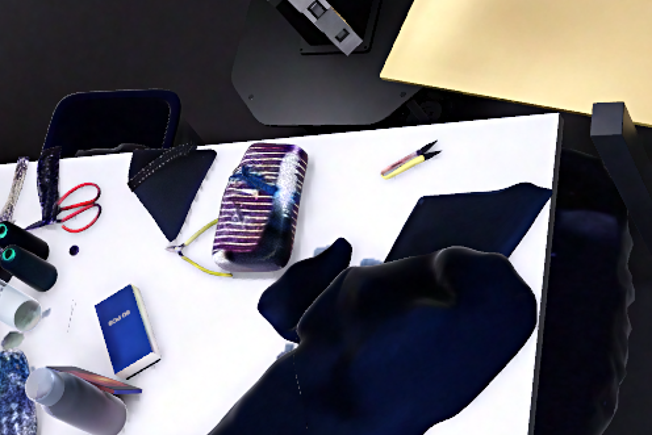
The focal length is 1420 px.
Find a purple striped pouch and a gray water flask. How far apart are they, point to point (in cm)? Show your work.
Purple striped pouch: pixel (272, 206), depth ≈ 234.3 cm
Gray water flask: pixel (108, 409), depth ≈ 236.3 cm
Offset in the image plane ≈ 43.3 cm
Depth offset = 236.3 − 234.3 = 2.0 cm
Total distance = √(offset in the image plane² + depth offset²) = √(43.3² + 2.0²) = 43.3 cm
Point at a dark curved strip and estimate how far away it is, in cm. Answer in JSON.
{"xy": [47, 203], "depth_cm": 267.1}
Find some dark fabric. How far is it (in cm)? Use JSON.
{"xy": [153, 185], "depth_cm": 256.3}
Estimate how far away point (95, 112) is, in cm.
338.2
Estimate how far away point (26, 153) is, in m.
3.853
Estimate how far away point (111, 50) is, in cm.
384.1
